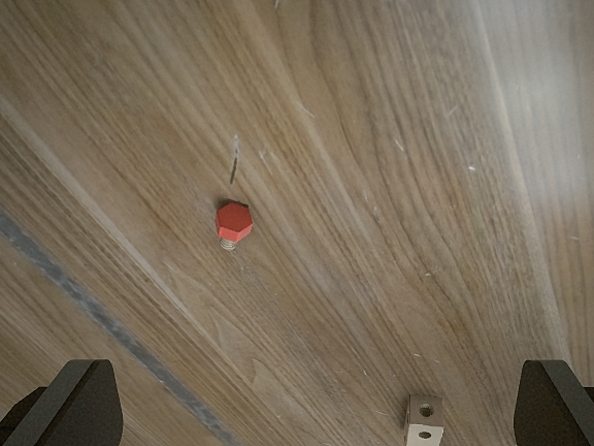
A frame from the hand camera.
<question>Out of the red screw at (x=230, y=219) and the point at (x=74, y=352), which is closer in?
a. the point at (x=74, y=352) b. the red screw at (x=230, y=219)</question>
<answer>b. the red screw at (x=230, y=219)</answer>
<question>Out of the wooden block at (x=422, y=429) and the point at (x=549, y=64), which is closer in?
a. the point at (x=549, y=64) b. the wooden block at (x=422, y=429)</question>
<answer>a. the point at (x=549, y=64)</answer>
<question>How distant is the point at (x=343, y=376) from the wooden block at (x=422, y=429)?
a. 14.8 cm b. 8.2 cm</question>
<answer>b. 8.2 cm</answer>
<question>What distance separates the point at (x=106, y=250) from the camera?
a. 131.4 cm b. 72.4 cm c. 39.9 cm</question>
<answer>c. 39.9 cm</answer>
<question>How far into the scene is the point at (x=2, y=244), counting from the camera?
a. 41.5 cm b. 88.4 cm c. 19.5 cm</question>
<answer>a. 41.5 cm</answer>
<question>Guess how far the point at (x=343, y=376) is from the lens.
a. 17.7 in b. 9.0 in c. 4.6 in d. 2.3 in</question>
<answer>a. 17.7 in</answer>
